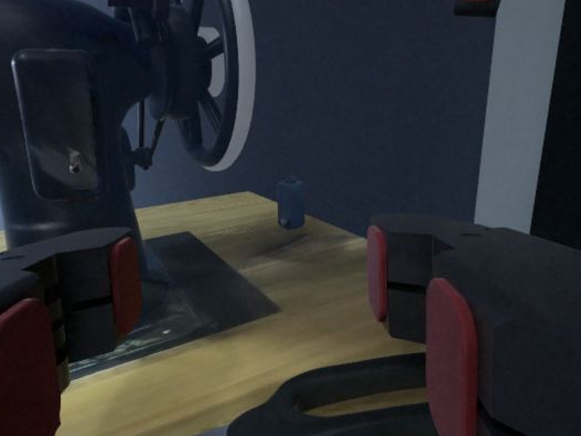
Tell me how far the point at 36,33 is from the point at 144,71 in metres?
0.06

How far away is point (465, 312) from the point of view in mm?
74

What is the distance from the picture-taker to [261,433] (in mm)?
133

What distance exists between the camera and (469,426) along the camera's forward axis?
0.07 m

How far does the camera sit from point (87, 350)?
0.438 ft

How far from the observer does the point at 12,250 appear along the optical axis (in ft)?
0.44

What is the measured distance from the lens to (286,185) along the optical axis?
0.36m

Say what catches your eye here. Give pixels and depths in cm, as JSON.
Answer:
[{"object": "sewing machine hand wheel", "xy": [196, 51], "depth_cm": 23.0}]

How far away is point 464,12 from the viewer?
419mm

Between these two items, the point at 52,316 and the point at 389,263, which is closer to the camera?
the point at 52,316

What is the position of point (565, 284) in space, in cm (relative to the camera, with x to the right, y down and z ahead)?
(4.8, 1.2, 7.3)

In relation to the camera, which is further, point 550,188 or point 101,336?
point 550,188

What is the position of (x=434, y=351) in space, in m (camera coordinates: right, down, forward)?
(0.032, 0.030, 0.090)

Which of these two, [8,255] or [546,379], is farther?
[8,255]

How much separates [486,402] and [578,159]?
0.69 meters

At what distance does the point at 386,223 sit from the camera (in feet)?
0.51

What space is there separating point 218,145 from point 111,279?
0.12 meters

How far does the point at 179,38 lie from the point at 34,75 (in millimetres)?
79
